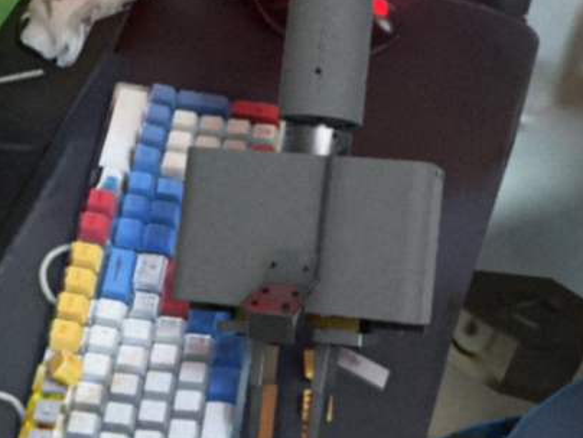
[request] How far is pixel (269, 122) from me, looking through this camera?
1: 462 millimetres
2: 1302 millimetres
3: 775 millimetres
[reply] 3
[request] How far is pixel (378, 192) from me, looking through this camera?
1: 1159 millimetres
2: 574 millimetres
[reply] 2
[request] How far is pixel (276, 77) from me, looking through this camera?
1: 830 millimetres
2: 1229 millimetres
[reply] 1
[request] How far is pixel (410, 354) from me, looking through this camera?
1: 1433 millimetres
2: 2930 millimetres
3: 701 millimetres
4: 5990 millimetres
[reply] 3
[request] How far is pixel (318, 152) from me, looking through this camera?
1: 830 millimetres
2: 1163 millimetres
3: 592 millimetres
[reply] 3
